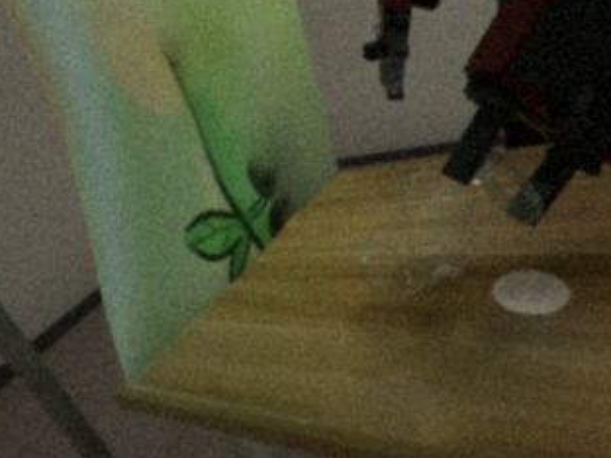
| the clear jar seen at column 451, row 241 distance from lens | 32.6cm |
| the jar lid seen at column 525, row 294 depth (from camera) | 37.0cm |
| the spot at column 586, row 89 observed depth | 28.0cm |
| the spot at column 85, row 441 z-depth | 43.6cm |
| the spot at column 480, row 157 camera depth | 29.6cm |
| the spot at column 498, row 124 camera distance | 28.7cm |
